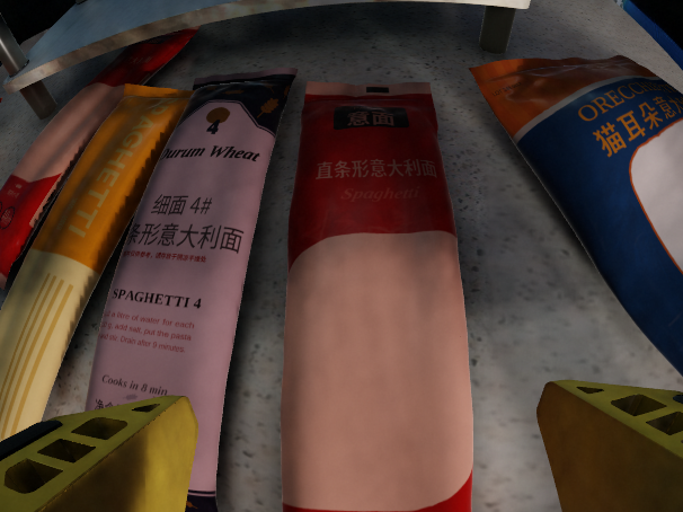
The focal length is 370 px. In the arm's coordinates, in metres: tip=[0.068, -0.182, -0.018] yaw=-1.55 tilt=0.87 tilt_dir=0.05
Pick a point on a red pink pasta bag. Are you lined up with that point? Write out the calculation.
Red pink pasta bag: at (396, 273)
Where the gripper would land if lowered straight down: (370, 425)
Gap right in the image ≈ 0.013 m
Gap up in the image ≈ 0.061 m
Image right, in the arm's axes = (cos(yaw), sin(yaw)) = (cos(-1.55), sin(-1.55)) = (0.021, -1.000)
Image up, in the arm's axes = (-sin(yaw), cos(yaw)) = (1.000, 0.021)
Move = gap right × image right + gap up × image up = 0.013 × (0.021, -1.000) + 0.061 × (1.000, 0.021) = (0.061, -0.012) m
Goal = tip + move = (0.068, -0.182) + (0.061, -0.012) = (0.129, -0.194) m
Length of the move = √(0.061² + (-0.012)²) = 0.062 m
Lined up (within 0.02 m)? 0.062 ≥ 0.02, so no
